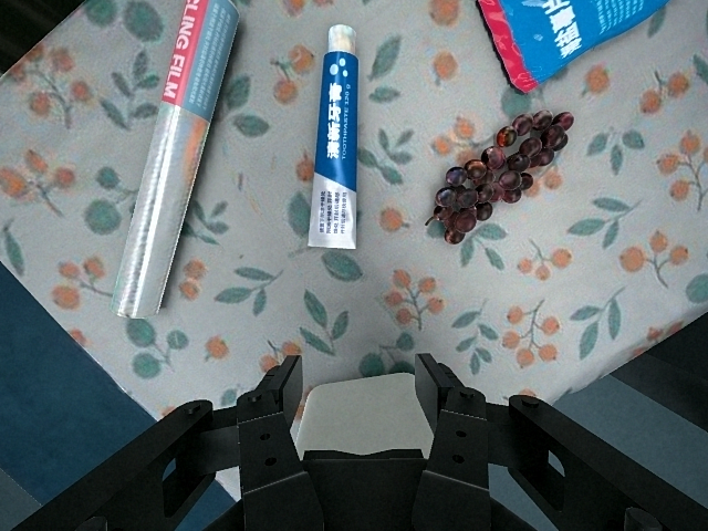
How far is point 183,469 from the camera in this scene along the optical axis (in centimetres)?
8.7

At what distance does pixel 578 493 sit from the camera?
69 millimetres

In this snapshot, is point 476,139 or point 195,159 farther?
point 476,139

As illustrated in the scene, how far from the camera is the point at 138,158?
0.921 feet

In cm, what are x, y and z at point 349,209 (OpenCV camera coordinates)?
(-0.5, -5.6, 28.1)

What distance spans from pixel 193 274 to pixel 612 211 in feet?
1.480

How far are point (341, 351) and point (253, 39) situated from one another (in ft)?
1.066

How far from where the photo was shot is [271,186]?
28.7cm

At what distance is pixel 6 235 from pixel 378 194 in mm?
387

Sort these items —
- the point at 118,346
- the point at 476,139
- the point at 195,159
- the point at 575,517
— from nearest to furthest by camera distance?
the point at 575,517 → the point at 195,159 → the point at 476,139 → the point at 118,346

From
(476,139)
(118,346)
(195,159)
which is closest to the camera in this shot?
(195,159)

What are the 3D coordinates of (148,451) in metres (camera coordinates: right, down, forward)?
(-0.053, 0.048, 0.073)

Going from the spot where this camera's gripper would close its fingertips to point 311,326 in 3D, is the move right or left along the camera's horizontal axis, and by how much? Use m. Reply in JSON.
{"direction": "left", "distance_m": 0.050}

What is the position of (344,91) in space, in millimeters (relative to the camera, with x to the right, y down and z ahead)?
(-8, -153, 247)

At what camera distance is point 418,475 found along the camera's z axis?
0.065 meters

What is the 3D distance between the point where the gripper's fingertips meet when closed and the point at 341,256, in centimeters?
17.3

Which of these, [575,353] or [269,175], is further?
[575,353]

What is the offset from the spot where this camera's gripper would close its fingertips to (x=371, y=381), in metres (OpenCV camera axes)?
(0.016, 0.072, 0.168)

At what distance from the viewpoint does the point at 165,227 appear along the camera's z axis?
26.0cm

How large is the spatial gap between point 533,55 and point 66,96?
1.465ft

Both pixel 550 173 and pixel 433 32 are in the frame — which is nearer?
pixel 433 32

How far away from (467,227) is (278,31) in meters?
0.256

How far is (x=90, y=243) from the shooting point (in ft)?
0.961

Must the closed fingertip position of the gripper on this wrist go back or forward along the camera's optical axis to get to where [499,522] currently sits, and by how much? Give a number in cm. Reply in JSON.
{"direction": "back", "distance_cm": 8.7}

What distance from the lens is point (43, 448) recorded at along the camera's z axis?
0.330 meters

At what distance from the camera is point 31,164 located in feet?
0.917

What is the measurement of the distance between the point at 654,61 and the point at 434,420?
40.7 cm
